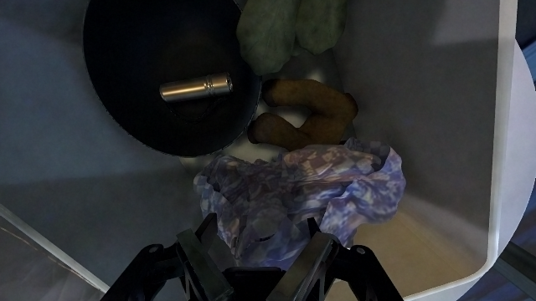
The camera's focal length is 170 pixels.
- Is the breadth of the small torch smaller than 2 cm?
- no
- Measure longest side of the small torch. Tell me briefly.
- The length of the small torch is about 9.1 cm.
